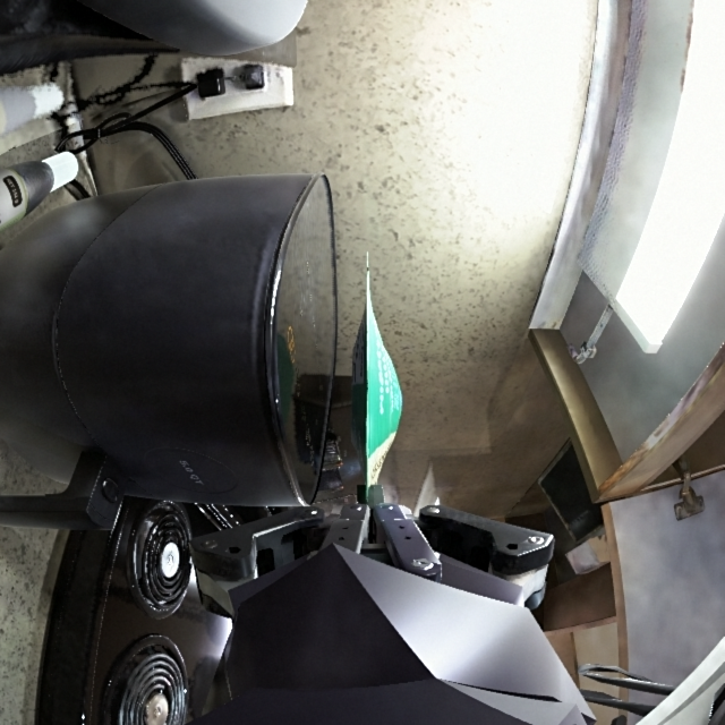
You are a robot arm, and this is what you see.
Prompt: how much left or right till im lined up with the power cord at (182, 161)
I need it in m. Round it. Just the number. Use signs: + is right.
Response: -0.20

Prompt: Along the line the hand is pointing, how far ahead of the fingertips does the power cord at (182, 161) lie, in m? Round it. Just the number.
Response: 0.12

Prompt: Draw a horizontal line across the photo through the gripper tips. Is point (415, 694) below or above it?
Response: below

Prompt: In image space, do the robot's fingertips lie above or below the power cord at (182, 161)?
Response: below

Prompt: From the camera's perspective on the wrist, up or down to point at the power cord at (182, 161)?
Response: up

